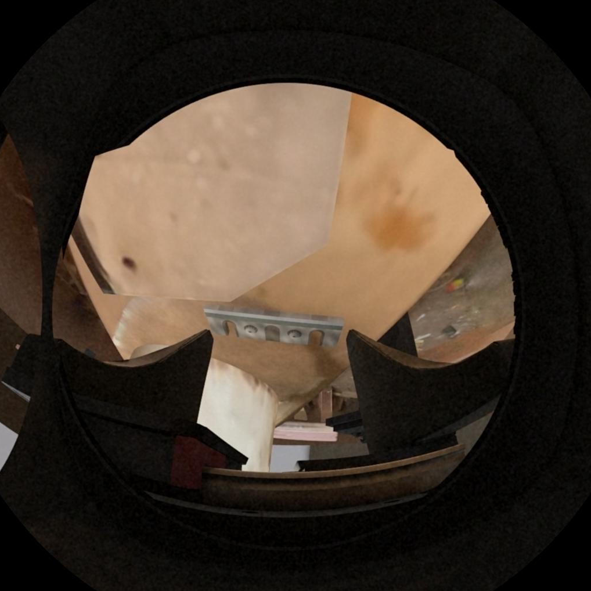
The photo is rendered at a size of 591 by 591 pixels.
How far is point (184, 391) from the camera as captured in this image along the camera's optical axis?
10.4 cm

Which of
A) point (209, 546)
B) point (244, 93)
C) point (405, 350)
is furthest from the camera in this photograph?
point (405, 350)

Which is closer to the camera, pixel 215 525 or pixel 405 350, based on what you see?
pixel 215 525

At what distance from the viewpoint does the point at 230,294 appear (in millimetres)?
81

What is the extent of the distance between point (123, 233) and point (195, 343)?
73 mm

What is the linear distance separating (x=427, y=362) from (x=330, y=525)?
76mm

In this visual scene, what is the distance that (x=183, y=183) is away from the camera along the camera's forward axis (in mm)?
53

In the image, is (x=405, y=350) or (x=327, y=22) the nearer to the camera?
(x=327, y=22)

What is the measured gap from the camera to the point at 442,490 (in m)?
0.01

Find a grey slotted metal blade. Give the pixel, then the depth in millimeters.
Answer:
[296,322], 143 millimeters

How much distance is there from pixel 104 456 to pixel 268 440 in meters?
0.23

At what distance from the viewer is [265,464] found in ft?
0.62

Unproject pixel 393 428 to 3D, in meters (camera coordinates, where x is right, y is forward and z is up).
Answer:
(0.039, 0.084, -0.053)

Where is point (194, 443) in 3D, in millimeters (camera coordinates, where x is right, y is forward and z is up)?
(-14, 28, -21)

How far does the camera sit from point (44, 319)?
9 millimetres

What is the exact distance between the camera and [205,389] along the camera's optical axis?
179 millimetres

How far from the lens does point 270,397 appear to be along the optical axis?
0.745 ft

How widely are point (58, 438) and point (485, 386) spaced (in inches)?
2.62
